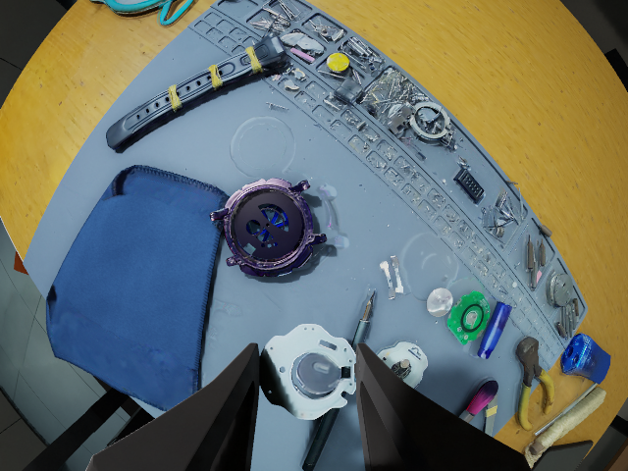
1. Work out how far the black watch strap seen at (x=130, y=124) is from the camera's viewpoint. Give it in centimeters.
15.3 centimeters
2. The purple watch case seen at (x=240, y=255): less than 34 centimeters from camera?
yes
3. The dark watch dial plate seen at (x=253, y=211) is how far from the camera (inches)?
6.1 inches
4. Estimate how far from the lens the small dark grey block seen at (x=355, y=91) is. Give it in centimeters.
15.9 centimeters
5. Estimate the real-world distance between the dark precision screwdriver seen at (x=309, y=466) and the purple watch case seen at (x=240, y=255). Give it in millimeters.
166 millimeters
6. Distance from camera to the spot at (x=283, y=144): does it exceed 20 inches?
no
